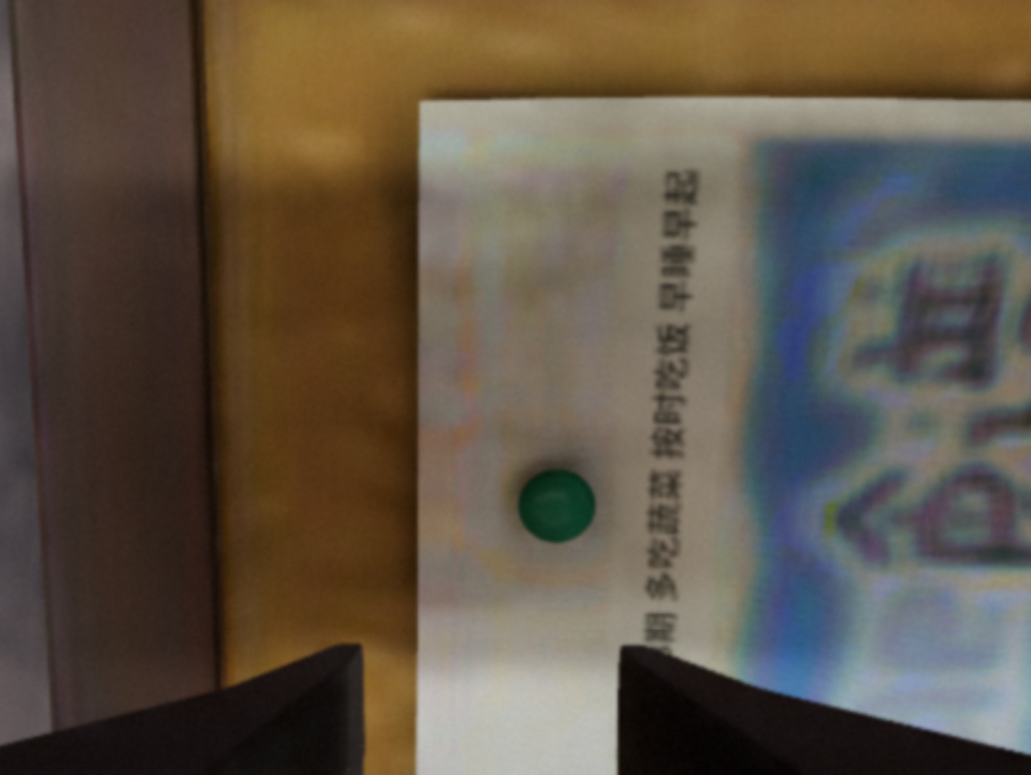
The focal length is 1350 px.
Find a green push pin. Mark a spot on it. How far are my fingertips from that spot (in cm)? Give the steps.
Where the fingertips would meet: at (491, 705), depth ≈ 13.7 cm
Green push pin: at (564, 503), depth ≈ 19.1 cm
Ahead = object depth - fingertip depth = 19.1 - 13.7 = 5.4 cm
Right of the fingertips ≈ 1.1 cm
Down from the fingertips ≈ -0.9 cm
Total distance = sqrt(ahead^2 + right^2 + down^2) = sqrt(5.4^2 + 1.1^2 + (-0.9)^2) = 5.6 cm
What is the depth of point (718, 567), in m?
0.197
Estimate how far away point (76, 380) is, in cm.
18.9
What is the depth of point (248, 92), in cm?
18.6
